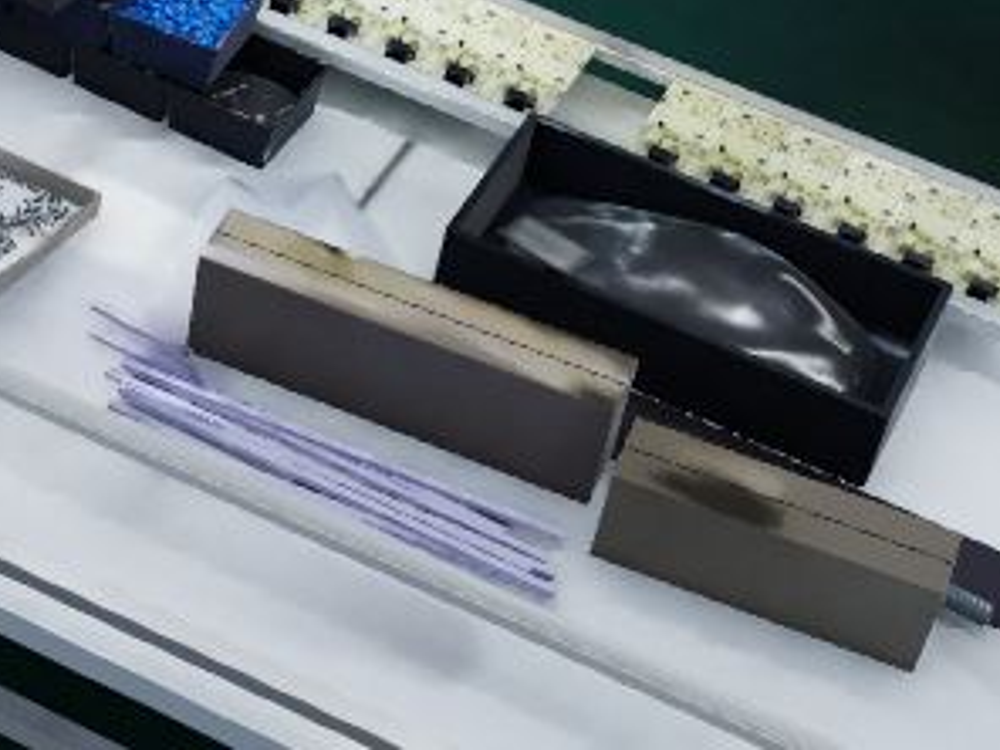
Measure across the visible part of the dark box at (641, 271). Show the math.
True span ≈ 44.6 cm
Edge pixels: (466, 197), (913, 388)
Apparent span = √((913 - 466)² + (388 - 197)²) = 486 px
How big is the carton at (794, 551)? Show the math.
True span ≈ 28.9 cm
Edge pixels: (609, 483), (942, 605)
Apparent span = √((942 - 609)² + (605 - 483)²) = 355 px
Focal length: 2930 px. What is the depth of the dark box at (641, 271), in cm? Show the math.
Depth = focal length × true span / apparent span = 2930 × 44.6 / 486 = 268.9 cm
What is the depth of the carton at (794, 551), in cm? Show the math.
Depth = focal length × true span / apparent span = 2930 × 28.9 / 355 = 238.5 cm
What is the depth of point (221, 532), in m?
2.493
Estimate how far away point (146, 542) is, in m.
2.474
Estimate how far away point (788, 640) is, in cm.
248.1
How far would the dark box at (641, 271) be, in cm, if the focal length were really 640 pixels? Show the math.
Depth = focal length × true span / apparent span = 640 × 44.6 / 486 = 58.7 cm
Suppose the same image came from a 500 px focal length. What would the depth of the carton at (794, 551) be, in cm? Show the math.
Depth = focal length × true span / apparent span = 500 × 28.9 / 355 = 40.7 cm
